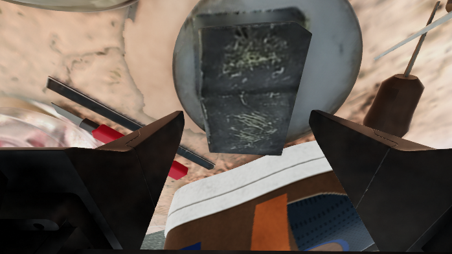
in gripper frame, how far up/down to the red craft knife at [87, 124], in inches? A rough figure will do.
down 1
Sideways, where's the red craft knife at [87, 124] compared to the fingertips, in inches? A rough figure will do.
left 6
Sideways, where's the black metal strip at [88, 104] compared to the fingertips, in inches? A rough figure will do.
left 5
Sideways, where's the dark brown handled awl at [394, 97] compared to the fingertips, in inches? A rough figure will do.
right 4
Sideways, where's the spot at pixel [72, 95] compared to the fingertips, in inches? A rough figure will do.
left 6
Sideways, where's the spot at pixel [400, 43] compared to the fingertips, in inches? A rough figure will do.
right 4
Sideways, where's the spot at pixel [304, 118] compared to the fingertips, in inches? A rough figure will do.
right 2
